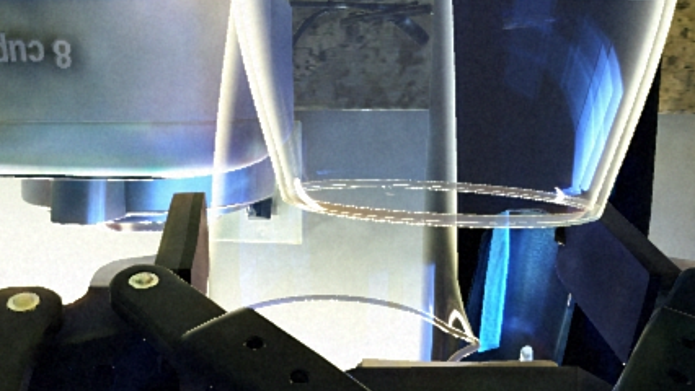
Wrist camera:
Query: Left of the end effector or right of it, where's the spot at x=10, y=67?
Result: Left
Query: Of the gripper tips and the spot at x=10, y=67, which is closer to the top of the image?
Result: The spot at x=10, y=67
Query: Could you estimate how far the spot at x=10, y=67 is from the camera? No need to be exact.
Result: 30 centimetres
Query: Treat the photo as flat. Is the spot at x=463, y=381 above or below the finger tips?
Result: Below
